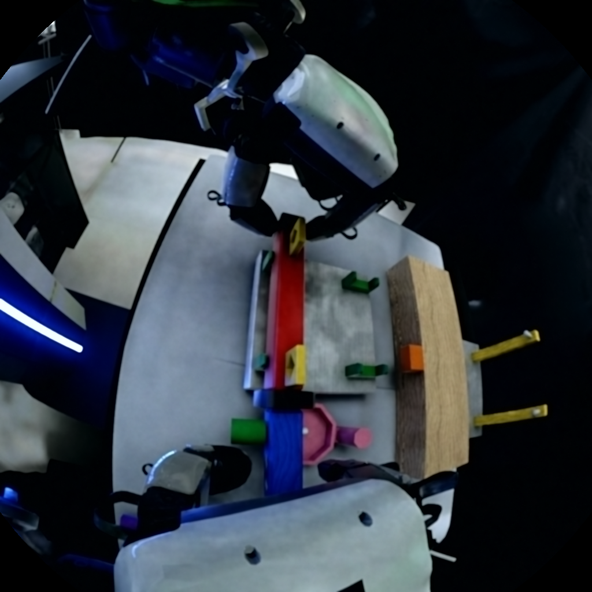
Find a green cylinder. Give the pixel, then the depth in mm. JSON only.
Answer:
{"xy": [245, 429], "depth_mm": 147}

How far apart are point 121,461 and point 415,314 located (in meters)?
0.320

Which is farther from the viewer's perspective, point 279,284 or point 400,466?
point 400,466

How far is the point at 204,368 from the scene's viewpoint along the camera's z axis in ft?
0.656

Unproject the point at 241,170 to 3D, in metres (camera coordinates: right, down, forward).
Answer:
(-0.035, -0.080, 0.145)

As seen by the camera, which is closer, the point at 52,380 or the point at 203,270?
the point at 203,270

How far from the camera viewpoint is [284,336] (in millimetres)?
172

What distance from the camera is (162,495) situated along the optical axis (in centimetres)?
6.5

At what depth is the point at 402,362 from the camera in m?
0.235

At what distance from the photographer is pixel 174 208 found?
252 millimetres

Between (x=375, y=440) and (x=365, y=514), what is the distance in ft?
0.699

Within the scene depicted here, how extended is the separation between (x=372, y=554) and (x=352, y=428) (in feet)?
0.558

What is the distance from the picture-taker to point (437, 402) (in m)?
0.218

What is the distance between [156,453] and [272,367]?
0.126 meters

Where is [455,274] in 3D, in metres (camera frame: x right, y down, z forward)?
(0.302, -0.041, 0.413)

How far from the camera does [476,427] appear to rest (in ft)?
0.887

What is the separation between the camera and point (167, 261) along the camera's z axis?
223mm

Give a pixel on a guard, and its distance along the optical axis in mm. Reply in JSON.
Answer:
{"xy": [285, 401], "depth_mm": 149}

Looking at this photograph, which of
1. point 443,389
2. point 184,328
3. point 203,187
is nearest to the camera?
point 184,328
